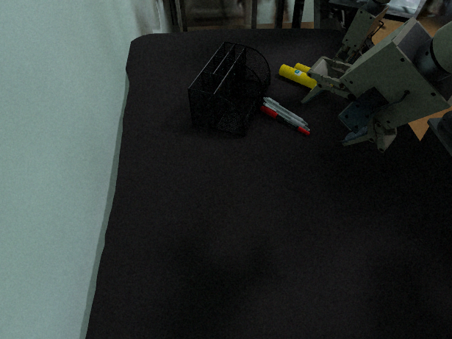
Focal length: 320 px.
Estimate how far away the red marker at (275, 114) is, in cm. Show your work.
Physical span ≈ 11.1 cm
Edge pixels: (260, 106), (298, 127)
Apparent span = √((298 - 260)² + (127 - 106)²) = 43 px
Distance from the camera = focal length · physical span / apparent span = 320 · 11.1 / 43 = 82.6 cm
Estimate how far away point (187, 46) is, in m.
1.005
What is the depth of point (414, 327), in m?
0.483
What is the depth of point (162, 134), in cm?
74.5
